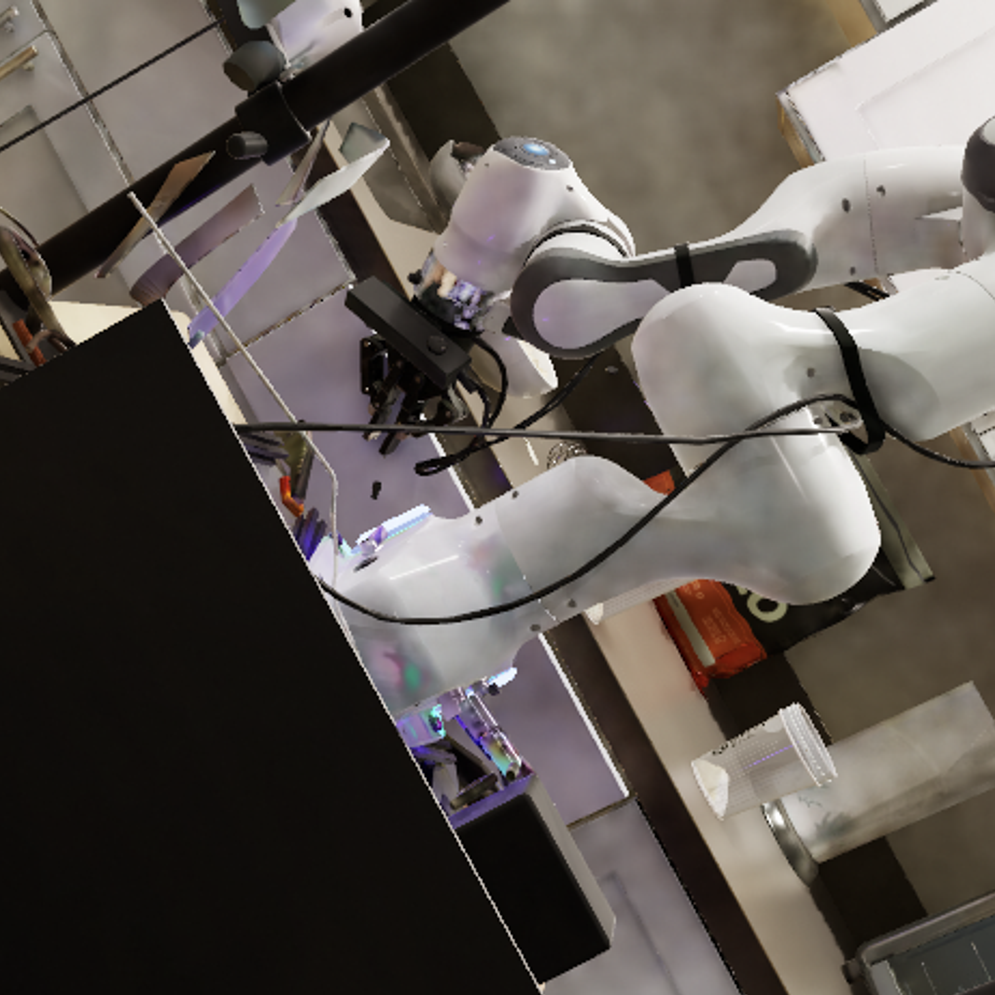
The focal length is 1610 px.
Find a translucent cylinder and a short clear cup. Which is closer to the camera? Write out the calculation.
Translucent cylinder: pixel (972, 748), depth ≈ 198.6 cm
Short clear cup: pixel (787, 757), depth ≈ 172.6 cm
Depths: 172.6 < 198.6
Closer to the camera: short clear cup
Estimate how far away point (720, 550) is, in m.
1.177
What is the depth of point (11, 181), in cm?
180.7
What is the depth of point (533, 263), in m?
1.416
